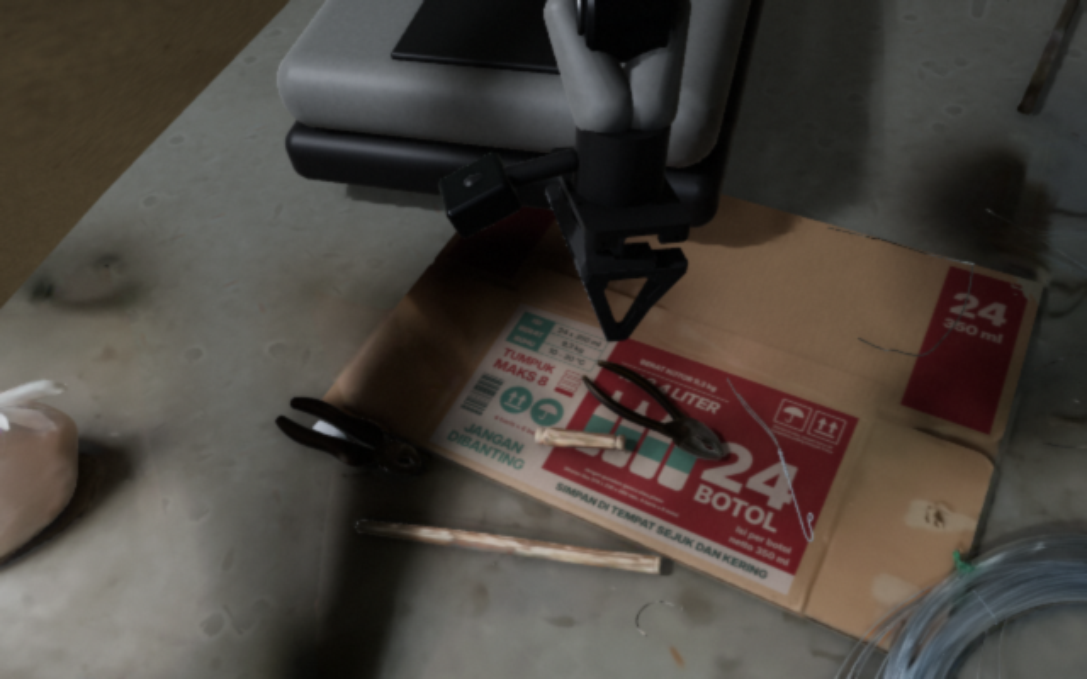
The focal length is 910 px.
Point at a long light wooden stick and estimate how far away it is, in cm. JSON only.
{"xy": [625, 564], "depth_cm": 76.0}
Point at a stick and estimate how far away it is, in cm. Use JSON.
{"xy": [1043, 65], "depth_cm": 110.9}
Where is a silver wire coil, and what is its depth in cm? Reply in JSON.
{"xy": [1025, 577], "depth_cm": 71.6}
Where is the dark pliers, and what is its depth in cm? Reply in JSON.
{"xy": [697, 433], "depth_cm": 82.4}
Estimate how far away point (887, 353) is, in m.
0.874
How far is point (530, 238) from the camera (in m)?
1.013
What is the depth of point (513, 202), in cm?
53.4
